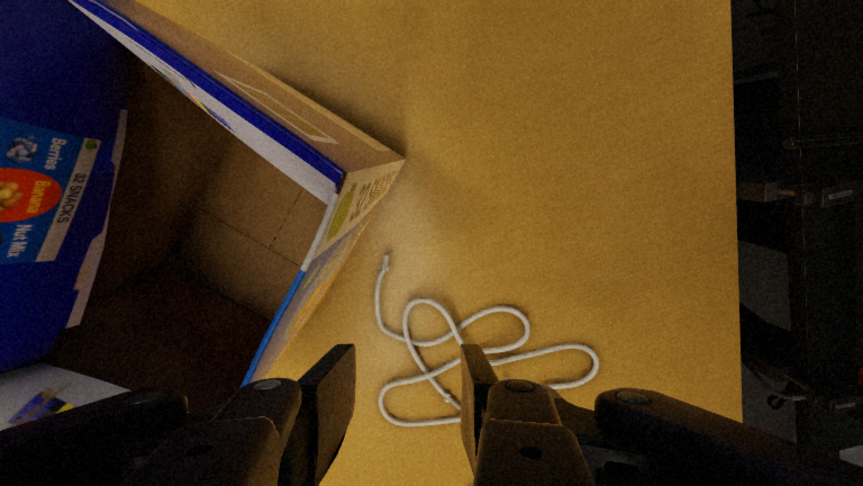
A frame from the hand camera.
How far does the TCP still need to travel forward to reach the level of the white string at (x=424, y=299), in centimetres? Tell me briefly.
Answer: 27.1 cm in the pointing direction.
How far does the TCP still need to travel forward to reach the level of the spot at (x=538, y=189), in centimetres? Tell me briefly.
Answer: 26.2 cm in the pointing direction.
How far does the TCP still need to travel forward to reach the level of the spot at (x=74, y=196), in centimetres? Tell me briefly.
Answer: 9.4 cm in the pointing direction.
How far does the TCP still need to travel forward to reach the level of the spot at (x=102, y=21), in centimetres? Tell me briefly.
Answer: 2.3 cm in the pointing direction.
How far apart sideways are the gripper tips and the spot at (x=102, y=21), and in what direction, in centimetres? Answer in a sentence.
Answer: It comes to 12.2 cm to the left.
Please report the left/right offset of the spot at (x=74, y=196) from the gripper. Report lengths in centimetres. Tell me briefly.
Answer: Roughly 20.2 cm to the left.
